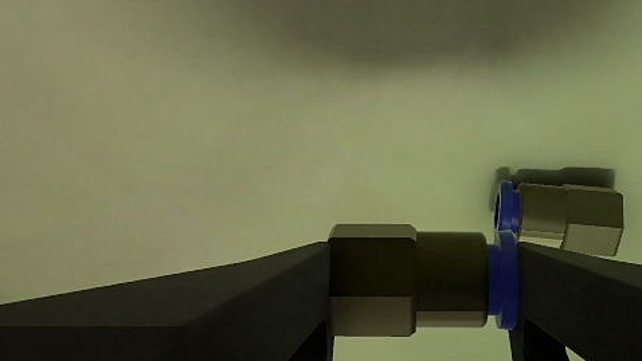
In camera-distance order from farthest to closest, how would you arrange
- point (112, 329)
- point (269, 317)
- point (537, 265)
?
point (537, 265), point (269, 317), point (112, 329)

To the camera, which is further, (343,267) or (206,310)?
(343,267)

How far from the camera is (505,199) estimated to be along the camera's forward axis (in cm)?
17.8

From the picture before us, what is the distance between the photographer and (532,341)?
0.107 meters

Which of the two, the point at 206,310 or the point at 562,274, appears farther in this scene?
the point at 562,274

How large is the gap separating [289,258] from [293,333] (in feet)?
0.037

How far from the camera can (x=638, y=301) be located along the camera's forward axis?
0.062 m

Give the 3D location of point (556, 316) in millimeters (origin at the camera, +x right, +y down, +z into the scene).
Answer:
(28, 16, 89)

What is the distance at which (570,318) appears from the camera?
3.27 inches

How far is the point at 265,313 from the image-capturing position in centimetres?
6.9

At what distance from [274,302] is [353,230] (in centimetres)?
4.7

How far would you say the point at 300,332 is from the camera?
87 millimetres

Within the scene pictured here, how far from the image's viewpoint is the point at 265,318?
69mm

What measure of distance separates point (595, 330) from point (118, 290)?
45 millimetres

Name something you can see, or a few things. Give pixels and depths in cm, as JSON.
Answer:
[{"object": "pipe connector", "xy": [365, 279], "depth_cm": 11.3}]

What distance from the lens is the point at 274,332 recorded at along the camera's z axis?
7.4 cm

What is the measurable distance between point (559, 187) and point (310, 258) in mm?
106

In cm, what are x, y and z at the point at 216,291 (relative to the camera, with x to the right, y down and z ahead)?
(-0.8, 0.9, 6.3)
